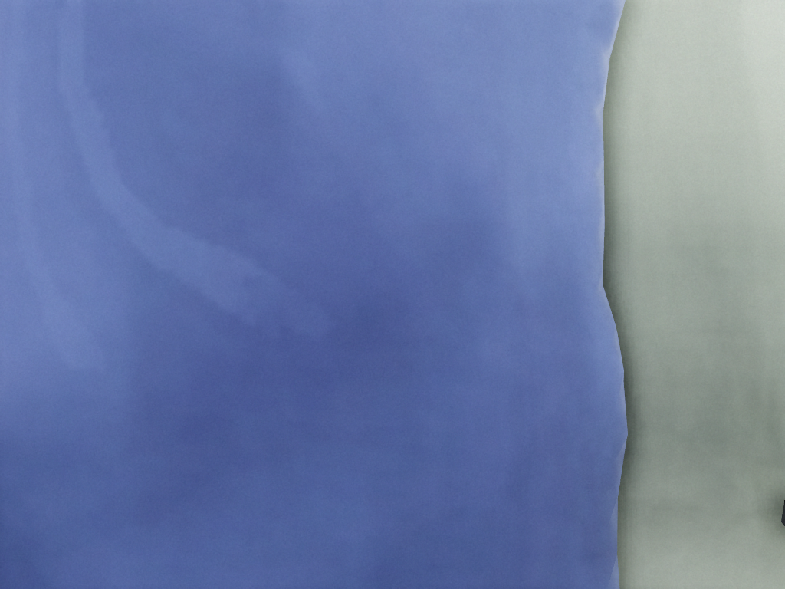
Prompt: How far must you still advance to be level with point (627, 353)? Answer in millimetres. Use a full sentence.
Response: Point (627, 353) lies ahead of the gripper tips, along the gripper axis, by 12 millimetres.

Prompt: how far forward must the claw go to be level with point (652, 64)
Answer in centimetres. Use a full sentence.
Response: The fingertips would come level with point (652, 64) after a forward move of 2.5 centimetres.

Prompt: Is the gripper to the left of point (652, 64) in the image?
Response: yes

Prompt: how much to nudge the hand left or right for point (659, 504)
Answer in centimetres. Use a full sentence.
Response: Compared with the fingertips, point (659, 504) sits off to the side by 2.4 centimetres to the right.

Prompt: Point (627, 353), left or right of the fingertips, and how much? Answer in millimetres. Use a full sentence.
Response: Lining my fingers up with point (627, 353) takes a sideways move of 22 millimetres to the right.

